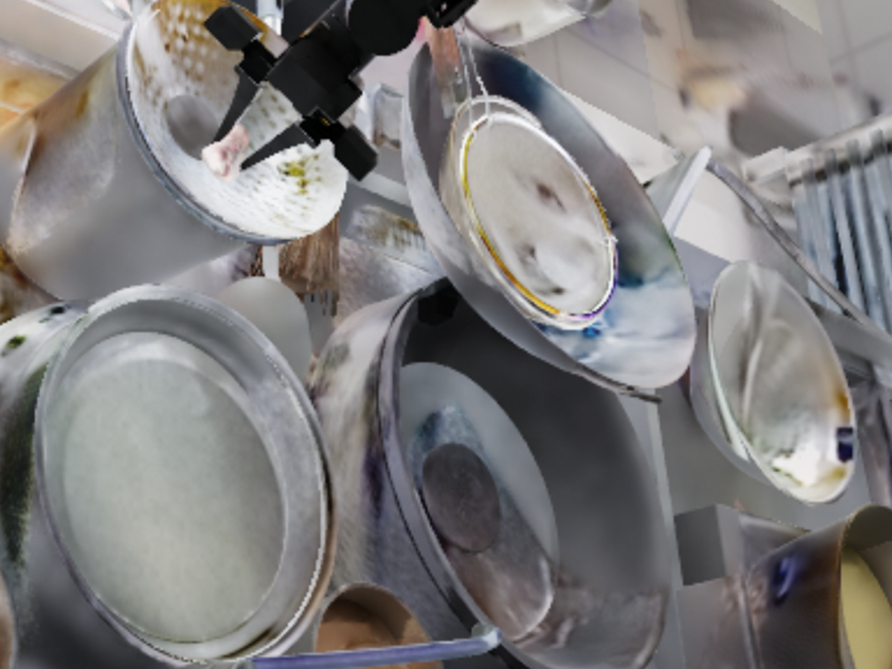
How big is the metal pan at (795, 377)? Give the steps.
Physical size ≈ 33.7 cm
Opposite edges: (715, 283), (826, 506)
Apparent size = sqrt((826 - 715)^2 + (506 - 283)^2) = 249 px
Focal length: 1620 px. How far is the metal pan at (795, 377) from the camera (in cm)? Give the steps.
Distance from the camera = focal length * physical size / apparent size = 1620 * 33.7 / 249 = 219.3 cm
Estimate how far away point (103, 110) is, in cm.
133.2
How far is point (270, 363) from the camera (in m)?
1.41
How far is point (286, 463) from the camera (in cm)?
141.2
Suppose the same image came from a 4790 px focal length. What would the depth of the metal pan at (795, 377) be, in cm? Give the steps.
Distance from the camera = focal length * physical size / apparent size = 4790 * 33.7 / 249 = 648.3 cm
